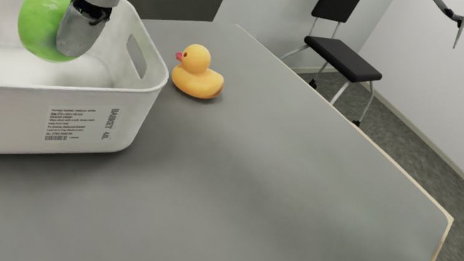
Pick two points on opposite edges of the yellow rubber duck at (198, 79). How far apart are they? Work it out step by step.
True span ≈ 7.1 cm
Endpoints: (183, 52), (208, 98)
Span in pixels = √((208 − 183)² + (98 − 52)²) = 52 px
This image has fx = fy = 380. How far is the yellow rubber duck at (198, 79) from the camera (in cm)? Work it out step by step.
Distance = focal length × true span ÷ span in pixels = 380 × 7.1 ÷ 52 = 51.9 cm
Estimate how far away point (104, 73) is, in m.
0.454
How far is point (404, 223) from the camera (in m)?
0.505
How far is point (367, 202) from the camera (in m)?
0.506
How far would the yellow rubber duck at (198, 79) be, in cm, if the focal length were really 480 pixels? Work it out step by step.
Distance = focal length × true span ÷ span in pixels = 480 × 7.1 ÷ 52 = 65.5 cm
